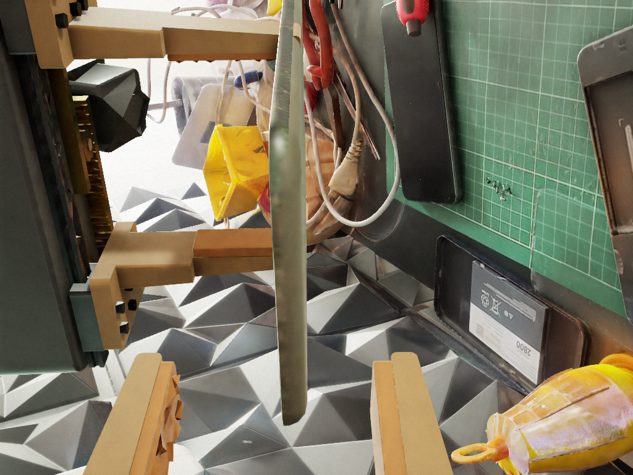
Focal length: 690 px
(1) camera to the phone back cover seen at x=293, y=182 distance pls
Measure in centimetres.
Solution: 12.5 cm
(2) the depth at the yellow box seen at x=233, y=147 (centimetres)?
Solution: 71.4 cm
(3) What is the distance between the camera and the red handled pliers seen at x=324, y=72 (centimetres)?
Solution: 61.0 cm
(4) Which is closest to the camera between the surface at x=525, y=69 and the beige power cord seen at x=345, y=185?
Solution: the surface at x=525, y=69
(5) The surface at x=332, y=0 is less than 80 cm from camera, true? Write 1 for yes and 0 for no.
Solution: 1
